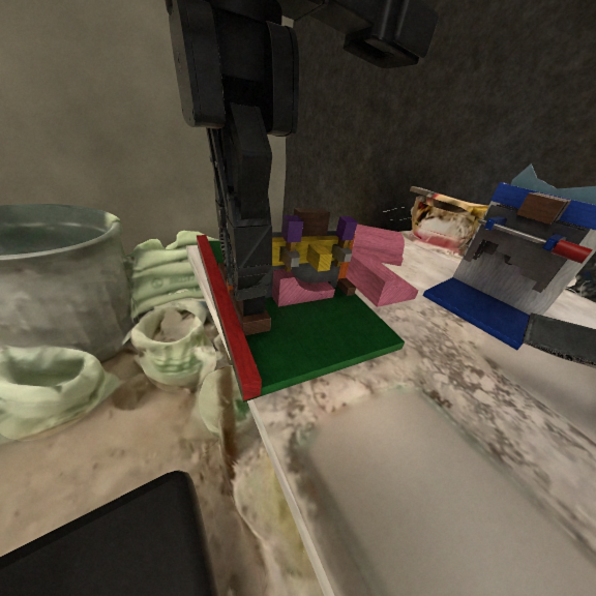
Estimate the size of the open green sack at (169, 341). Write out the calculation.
Real span ≈ 34.4 cm
Edges: (154, 311), (193, 387)
Span in pixels = √((193 - 154)² + (387 - 311)²) = 85 px
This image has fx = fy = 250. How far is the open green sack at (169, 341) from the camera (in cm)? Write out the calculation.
Distance = focal length × real span / span in pixels = 250 × 34.4 / 85 = 101.2 cm
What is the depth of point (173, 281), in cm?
110.9
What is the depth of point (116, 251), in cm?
95.3
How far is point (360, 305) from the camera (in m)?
0.30
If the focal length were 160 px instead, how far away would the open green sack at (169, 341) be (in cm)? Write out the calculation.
Distance = focal length × real span / span in pixels = 160 × 34.4 / 85 = 64.8 cm
